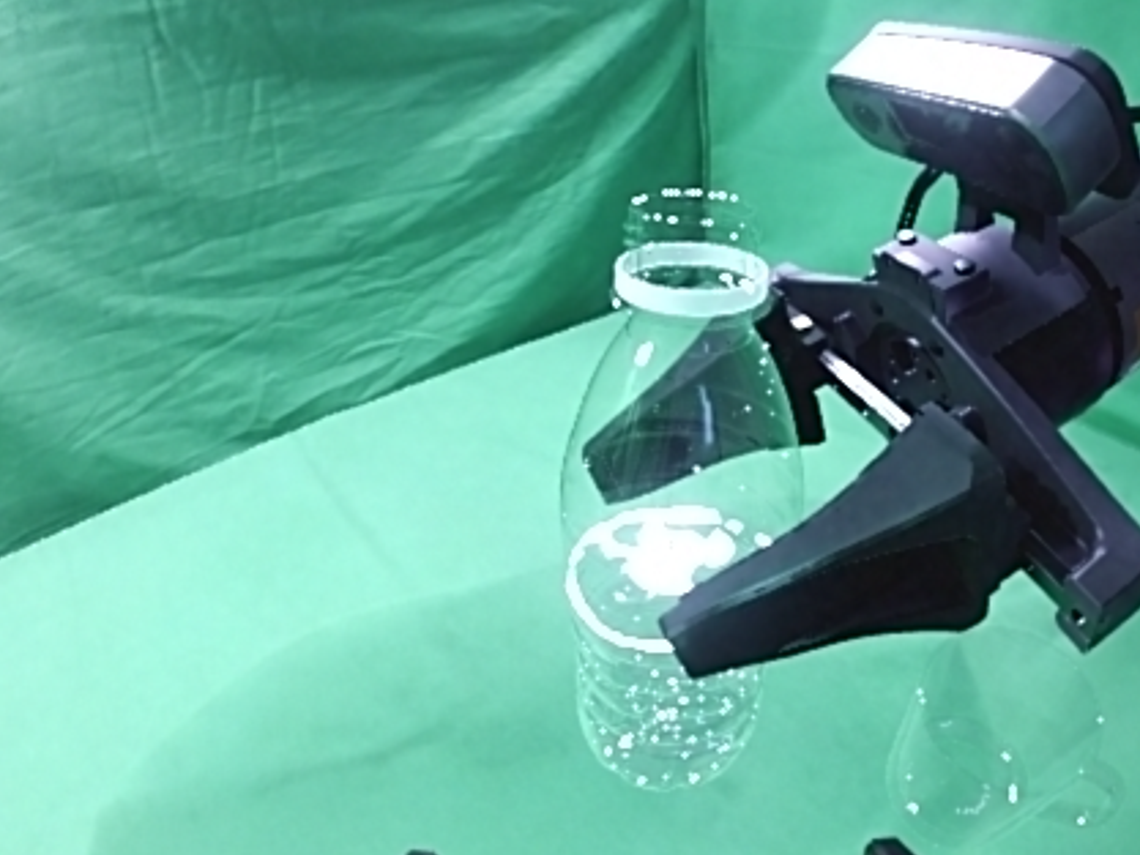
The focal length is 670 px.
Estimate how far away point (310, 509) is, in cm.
45.6
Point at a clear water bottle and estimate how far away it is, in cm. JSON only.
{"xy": [638, 430], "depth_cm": 13.0}
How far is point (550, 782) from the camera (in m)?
0.29
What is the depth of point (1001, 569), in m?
0.12
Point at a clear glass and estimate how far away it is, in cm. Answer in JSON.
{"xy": [1023, 708], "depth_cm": 26.9}
